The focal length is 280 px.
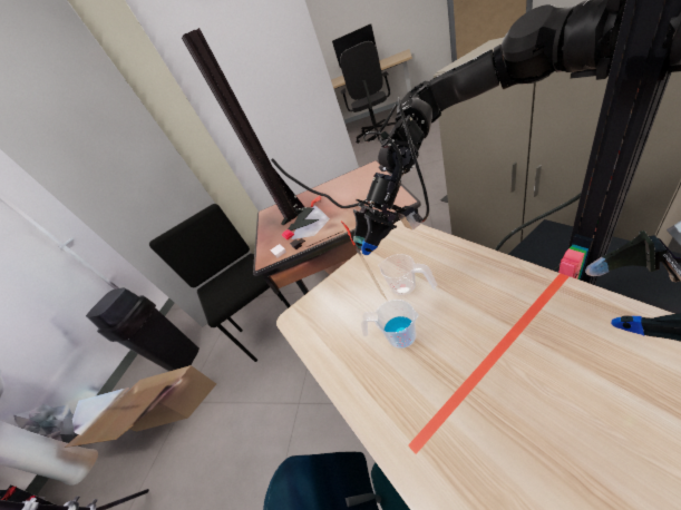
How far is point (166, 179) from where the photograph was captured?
1.703 metres

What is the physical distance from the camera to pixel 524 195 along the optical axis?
1.289 meters

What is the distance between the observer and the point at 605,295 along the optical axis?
1.956ft

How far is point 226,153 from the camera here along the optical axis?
6.286ft

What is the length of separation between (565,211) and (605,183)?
0.778 meters

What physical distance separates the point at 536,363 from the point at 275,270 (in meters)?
0.880

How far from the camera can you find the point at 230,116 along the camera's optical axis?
102.5 cm

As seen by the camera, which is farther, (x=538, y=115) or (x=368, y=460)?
(x=368, y=460)

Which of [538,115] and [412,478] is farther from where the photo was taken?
[538,115]

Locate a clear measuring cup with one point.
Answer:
(404, 314)

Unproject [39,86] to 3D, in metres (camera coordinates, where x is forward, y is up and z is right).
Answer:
(1.303, 0.780, -1.392)

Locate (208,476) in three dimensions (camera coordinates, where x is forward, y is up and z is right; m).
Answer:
(1.332, -1.073, -0.639)

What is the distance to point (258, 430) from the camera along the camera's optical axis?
141.7cm

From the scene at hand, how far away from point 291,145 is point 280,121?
0.177 m

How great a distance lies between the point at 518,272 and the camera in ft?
2.337

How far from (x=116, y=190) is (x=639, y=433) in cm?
219.2

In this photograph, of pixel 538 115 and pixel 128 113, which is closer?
pixel 538 115

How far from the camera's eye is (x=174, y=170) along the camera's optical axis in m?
1.708
